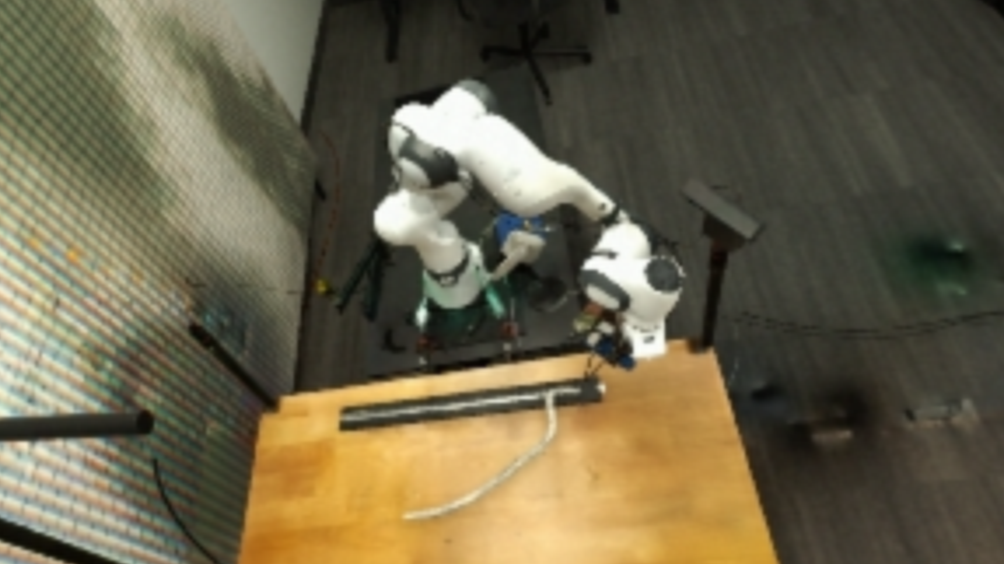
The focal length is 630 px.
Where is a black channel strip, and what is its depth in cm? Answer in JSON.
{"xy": [372, 418], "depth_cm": 163.5}
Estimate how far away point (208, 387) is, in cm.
196.8
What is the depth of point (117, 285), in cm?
167.6
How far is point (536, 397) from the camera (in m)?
1.563
